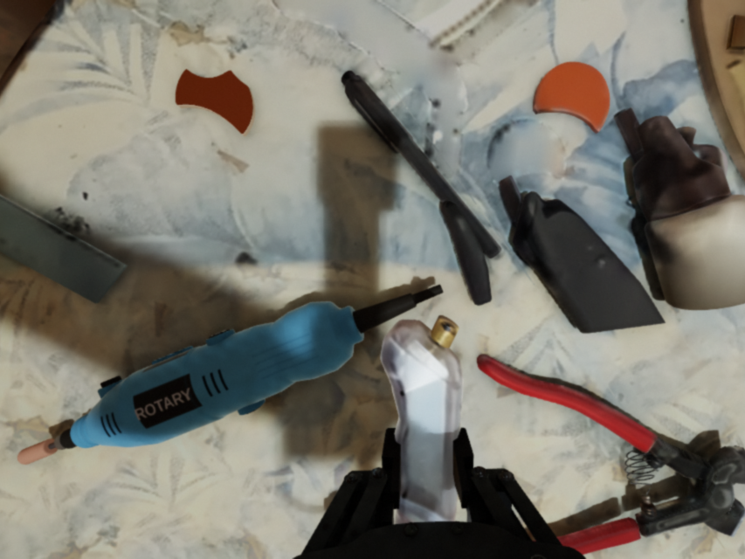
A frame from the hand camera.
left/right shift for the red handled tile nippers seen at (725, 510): 20cm to the right.
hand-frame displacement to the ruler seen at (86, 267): 21cm to the left; 7cm up; 8cm forward.
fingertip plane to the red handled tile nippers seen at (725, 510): 3cm.
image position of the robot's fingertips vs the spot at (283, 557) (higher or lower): Higher.
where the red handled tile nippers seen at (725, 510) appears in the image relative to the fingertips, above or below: Below.
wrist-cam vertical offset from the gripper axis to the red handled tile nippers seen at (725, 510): 8cm down.
